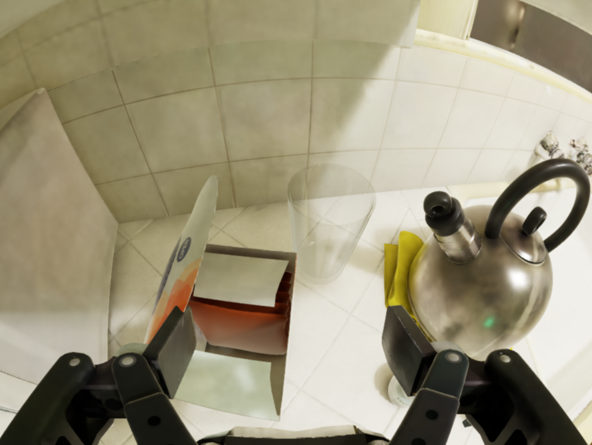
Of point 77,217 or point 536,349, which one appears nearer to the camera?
point 77,217

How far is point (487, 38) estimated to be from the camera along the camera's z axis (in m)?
0.399

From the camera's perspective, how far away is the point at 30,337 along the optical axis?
130 millimetres

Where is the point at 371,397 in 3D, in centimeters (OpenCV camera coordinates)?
(8.5, 19.3, 25.6)

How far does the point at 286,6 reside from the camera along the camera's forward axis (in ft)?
0.699

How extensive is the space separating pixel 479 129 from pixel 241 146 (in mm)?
389

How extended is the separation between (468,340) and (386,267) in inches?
6.08

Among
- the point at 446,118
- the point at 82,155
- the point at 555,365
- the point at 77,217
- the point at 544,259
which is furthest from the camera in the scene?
the point at 555,365

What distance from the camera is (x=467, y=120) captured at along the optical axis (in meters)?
0.361

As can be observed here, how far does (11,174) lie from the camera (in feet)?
0.453

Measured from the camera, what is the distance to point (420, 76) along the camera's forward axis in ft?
0.975

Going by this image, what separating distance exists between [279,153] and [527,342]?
462 millimetres

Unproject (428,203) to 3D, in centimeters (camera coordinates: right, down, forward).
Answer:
(11.1, -1.6, 21.2)

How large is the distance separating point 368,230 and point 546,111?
45.7 centimetres

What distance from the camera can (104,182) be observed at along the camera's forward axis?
329 millimetres

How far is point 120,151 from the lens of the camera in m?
0.300

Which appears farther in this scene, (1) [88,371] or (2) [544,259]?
(2) [544,259]
